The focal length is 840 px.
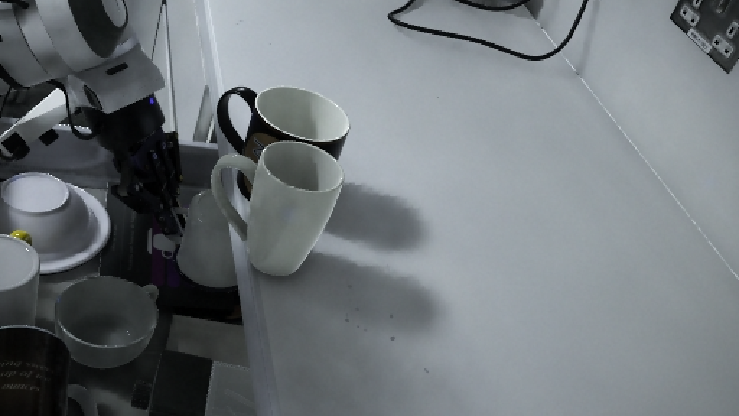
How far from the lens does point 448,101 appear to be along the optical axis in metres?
1.09

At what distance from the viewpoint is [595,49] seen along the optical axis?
1.27m

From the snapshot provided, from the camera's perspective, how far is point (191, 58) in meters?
1.20

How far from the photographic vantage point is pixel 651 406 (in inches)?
29.29

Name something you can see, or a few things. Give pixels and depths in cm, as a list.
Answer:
- white teacup (98,337): 86.0 cm
- plain white mug (293,169): 72.6 cm

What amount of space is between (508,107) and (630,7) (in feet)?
0.81

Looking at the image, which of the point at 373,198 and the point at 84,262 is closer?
the point at 373,198

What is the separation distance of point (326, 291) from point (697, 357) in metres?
0.38

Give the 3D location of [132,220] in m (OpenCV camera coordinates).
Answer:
(-0.284, 0.015, 1.010)

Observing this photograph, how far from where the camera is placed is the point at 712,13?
3.424 ft

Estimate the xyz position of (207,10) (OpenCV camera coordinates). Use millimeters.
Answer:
(-210, -254, 1088)

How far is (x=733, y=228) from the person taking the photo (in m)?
0.98

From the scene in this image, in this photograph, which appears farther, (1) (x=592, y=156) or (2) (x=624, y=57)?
(2) (x=624, y=57)

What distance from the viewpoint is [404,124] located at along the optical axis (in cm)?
100.8

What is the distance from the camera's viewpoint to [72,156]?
1028 millimetres

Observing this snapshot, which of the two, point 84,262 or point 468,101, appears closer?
point 84,262

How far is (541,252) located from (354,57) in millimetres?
390

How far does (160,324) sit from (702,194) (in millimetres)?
659
